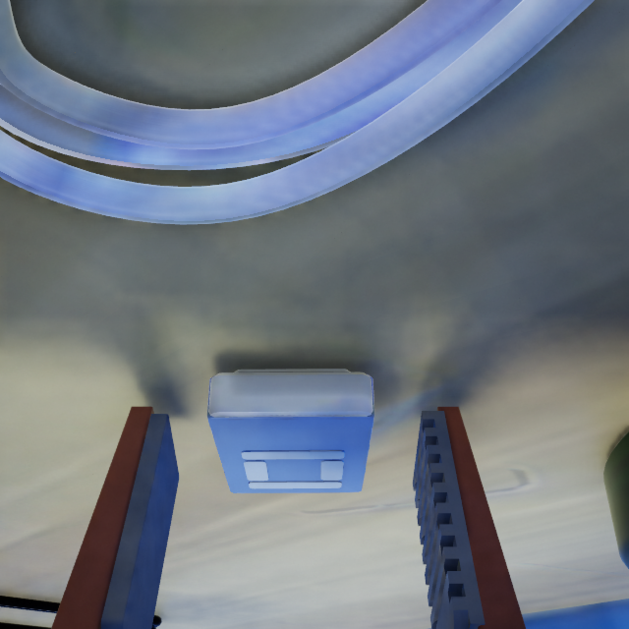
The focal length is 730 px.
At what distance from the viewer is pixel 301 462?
138 millimetres

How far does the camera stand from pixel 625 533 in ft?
0.505

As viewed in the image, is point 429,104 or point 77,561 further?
point 77,561

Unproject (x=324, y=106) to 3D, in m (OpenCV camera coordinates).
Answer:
(0.001, -0.019, 0.068)

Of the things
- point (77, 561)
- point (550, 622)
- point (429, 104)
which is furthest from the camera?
point (550, 622)

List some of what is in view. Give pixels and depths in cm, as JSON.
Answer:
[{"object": "small blue box", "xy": [317, 412], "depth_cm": 12.0}, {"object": "black wire rack", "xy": [16, 604], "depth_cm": 30.0}, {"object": "white coiled cable", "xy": [388, 74], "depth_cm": 6.4}]

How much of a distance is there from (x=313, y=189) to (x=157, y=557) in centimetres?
7.8

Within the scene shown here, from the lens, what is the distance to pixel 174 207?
75mm

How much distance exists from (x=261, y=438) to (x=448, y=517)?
0.114 feet

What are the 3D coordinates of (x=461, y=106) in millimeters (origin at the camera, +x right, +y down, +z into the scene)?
(13, -18, 62)

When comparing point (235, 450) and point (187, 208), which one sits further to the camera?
point (235, 450)

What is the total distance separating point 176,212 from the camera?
0.248 ft

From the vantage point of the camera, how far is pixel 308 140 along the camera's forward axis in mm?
75

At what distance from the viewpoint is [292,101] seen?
0.226 feet

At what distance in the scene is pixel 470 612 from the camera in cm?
10.1

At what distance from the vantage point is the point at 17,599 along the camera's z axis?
301 mm
